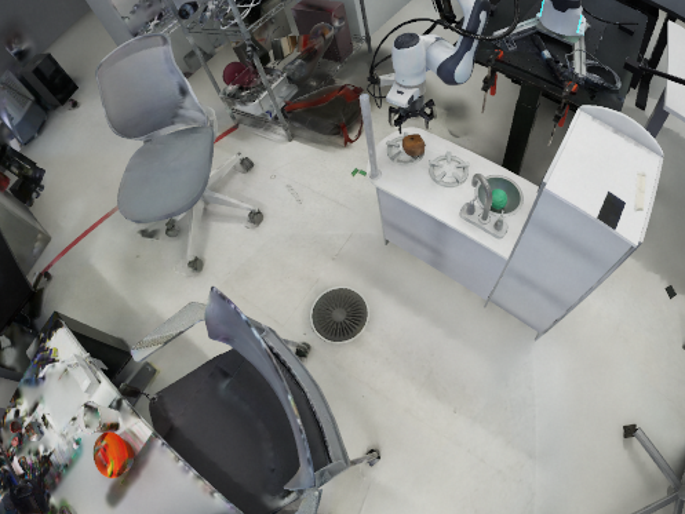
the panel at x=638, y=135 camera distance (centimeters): 73
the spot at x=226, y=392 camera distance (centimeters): 101
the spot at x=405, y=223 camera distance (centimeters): 138
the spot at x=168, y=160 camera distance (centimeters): 152
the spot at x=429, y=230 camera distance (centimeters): 130
